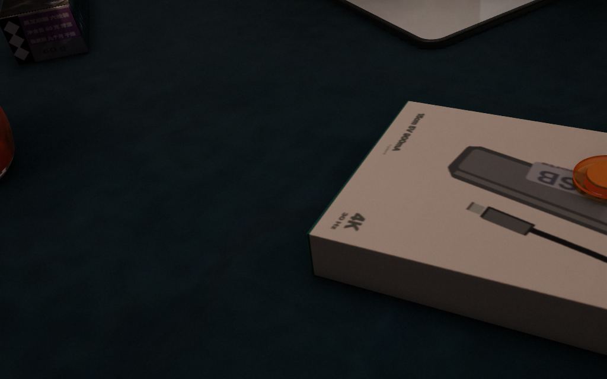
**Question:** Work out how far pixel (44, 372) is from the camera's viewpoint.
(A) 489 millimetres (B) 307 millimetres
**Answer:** B

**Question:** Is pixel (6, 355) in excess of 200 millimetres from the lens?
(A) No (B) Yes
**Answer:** B

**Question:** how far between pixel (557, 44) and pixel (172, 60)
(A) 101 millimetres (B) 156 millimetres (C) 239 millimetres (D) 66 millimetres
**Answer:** C

